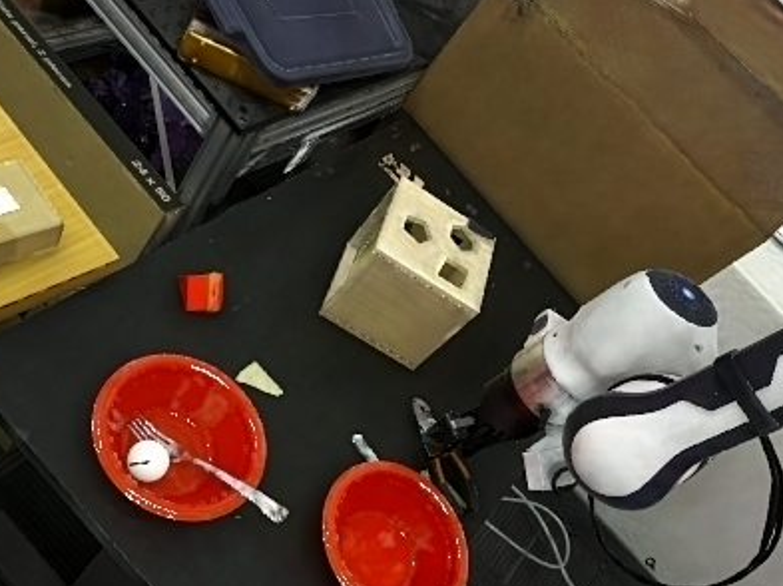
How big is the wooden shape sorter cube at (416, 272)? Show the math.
True size ≈ 19.0 cm
Edge pixels: (372, 344), (454, 211)
Apparent size = √((454 - 372)² + (344 - 211)²) = 156 px
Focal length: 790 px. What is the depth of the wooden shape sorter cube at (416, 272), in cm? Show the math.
Distance from the camera = focal length × true size / apparent size = 790 × 19.0 / 156 = 96.2 cm
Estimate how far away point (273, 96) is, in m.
1.00
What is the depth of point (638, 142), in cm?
106.4
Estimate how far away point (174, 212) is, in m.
1.07
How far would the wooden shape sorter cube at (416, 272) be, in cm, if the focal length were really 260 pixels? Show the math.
Distance from the camera = focal length × true size / apparent size = 260 × 19.0 / 156 = 31.7 cm
